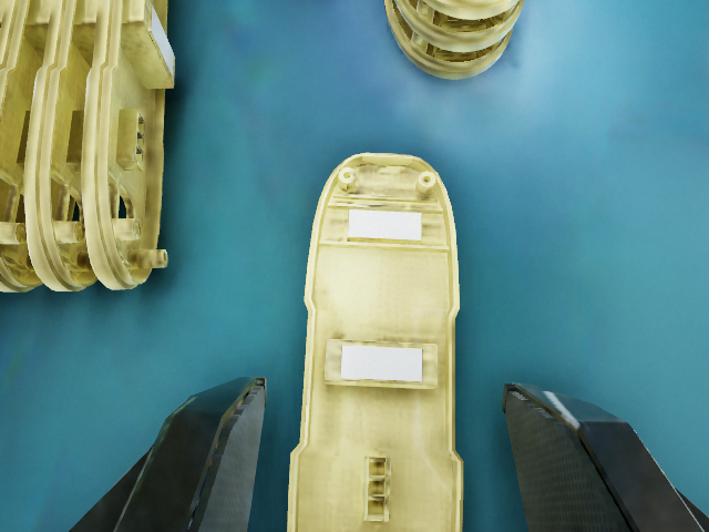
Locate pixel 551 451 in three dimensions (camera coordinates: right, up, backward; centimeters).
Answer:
(2.7, -2.5, -8.1)

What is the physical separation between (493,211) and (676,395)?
0.175 feet

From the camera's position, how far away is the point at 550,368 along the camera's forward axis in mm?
122

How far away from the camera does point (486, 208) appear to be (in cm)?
13.2

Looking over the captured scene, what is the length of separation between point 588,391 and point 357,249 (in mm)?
56

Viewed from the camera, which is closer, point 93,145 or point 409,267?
point 93,145

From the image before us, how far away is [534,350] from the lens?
0.405ft

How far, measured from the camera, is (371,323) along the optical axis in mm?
122

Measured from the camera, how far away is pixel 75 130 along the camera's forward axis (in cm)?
11.5

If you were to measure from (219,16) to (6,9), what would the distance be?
49 mm

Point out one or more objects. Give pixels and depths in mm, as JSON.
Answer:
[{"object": "yellow tray", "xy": [357, 264], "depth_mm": 126}]

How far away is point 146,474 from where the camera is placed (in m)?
0.06

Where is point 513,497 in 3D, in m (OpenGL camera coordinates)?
(0.031, -0.045, -0.115)

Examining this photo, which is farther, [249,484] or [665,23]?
[665,23]

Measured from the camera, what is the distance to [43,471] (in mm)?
115

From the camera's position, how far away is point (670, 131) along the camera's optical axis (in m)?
0.14

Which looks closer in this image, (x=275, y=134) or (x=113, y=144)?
(x=113, y=144)

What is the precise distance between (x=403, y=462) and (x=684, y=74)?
0.11m
